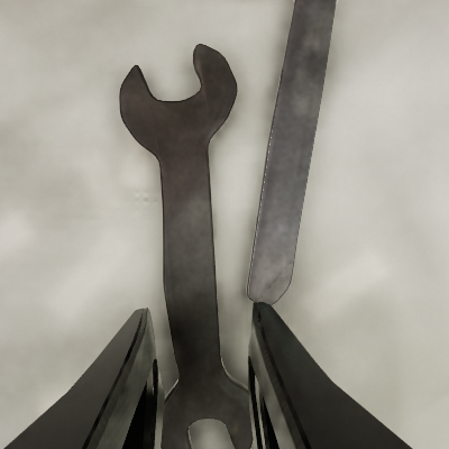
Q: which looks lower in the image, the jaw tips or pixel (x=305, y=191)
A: the jaw tips
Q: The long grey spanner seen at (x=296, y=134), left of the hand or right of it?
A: right
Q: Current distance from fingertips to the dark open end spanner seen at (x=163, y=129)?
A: approx. 5.8 centimetres
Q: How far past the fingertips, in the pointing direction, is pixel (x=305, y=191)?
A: approx. 3.8 centimetres
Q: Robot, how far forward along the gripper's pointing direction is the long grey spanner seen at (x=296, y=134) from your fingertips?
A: approx. 4.4 centimetres
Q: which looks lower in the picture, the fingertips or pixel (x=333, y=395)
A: pixel (x=333, y=395)
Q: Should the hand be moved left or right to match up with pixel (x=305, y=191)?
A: right
